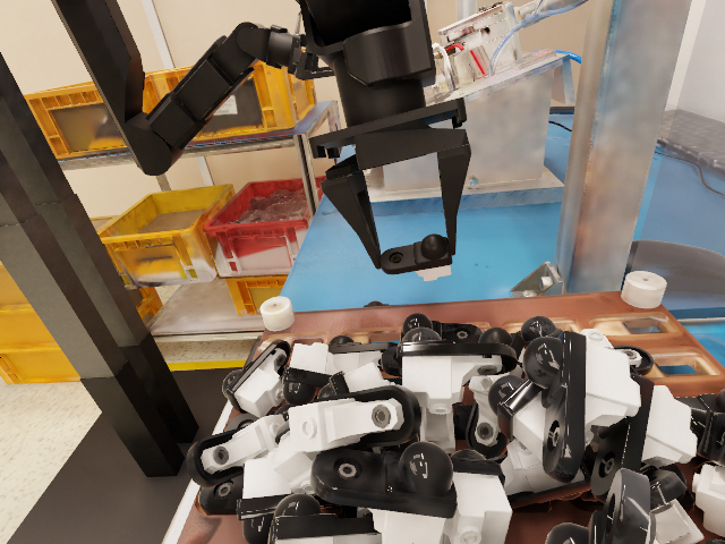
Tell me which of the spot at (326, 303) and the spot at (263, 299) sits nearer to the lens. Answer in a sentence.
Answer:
From the camera's viewpoint, the closer of the spot at (326, 303) and the spot at (263, 299) is the spot at (326, 303).
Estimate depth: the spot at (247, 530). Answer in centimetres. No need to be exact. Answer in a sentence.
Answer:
Seen from the camera, the spot at (247, 530) lies at a depth of 17cm.
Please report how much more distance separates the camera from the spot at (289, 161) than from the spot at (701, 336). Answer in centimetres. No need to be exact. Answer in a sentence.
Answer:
Measured from the camera, the spot at (289, 161) sits behind the spot at (701, 336) by 182cm.
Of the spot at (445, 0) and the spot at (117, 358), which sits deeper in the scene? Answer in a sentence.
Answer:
Of the spot at (445, 0) and the spot at (117, 358), the one sitting further away is the spot at (445, 0).
